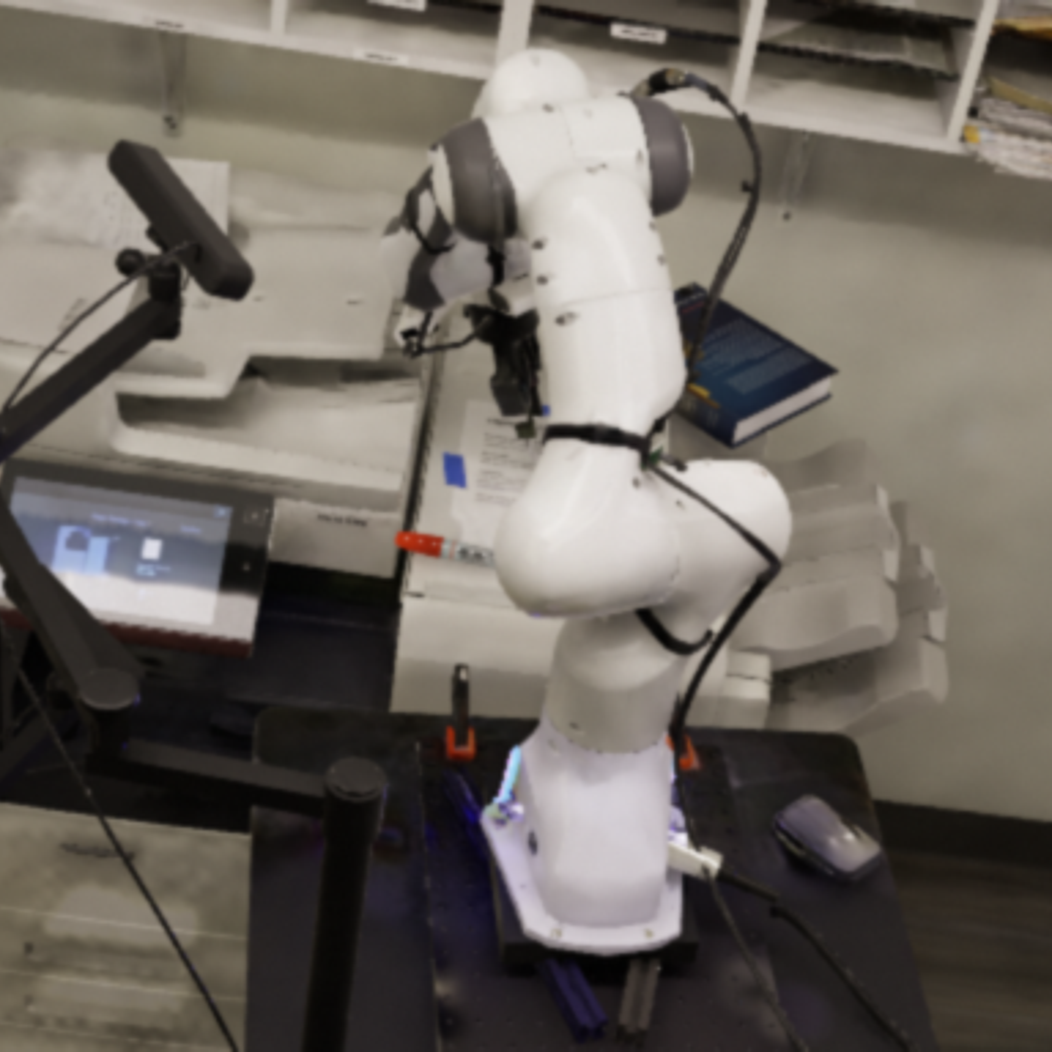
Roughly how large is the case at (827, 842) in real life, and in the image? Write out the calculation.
Real span ≈ 10.0 cm
Edge pixels: (783, 809), (867, 872)
Apparent span = √((867 − 783)² + (872 − 809)²) = 105 px
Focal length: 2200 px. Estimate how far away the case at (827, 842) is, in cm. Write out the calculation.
Distance = focal length × real span / apparent span = 2200 × 10.0 / 105 = 209.5 cm
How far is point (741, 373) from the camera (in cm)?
267.4
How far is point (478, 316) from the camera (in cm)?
236.5
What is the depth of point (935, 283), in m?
2.92
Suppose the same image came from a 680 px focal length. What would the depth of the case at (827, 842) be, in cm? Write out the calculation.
Distance = focal length × real span / apparent span = 680 × 10.0 / 105 = 64.8 cm
